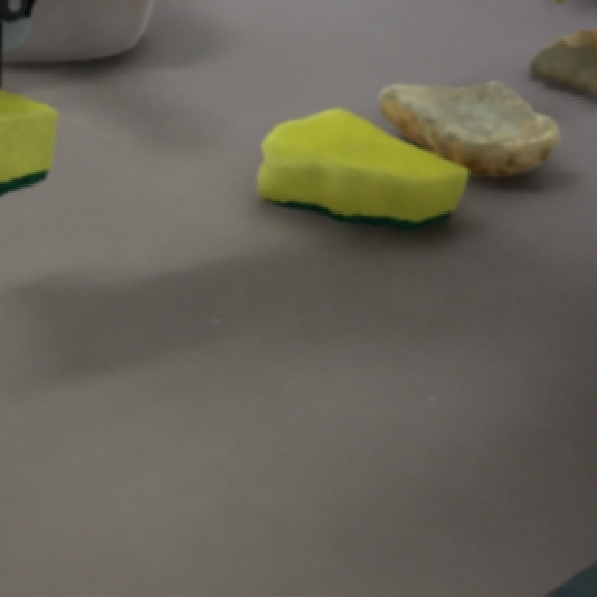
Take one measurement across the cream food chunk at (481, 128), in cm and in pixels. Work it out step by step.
Real span ≈ 7.4 cm
Edge pixels: (400, 128), (557, 128)
Span in the image = 557 − 400 = 157 px
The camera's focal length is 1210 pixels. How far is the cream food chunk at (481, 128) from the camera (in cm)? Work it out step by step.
Depth = focal length × real span / span in the image = 1210 × 7.4 / 157 = 57.0 cm
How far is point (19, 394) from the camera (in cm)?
37.7
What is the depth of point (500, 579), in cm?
31.7
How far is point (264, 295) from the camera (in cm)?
45.1
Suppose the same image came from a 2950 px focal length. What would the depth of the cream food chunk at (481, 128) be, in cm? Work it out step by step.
Depth = focal length × real span / span in the image = 2950 × 7.4 / 157 = 139.0 cm
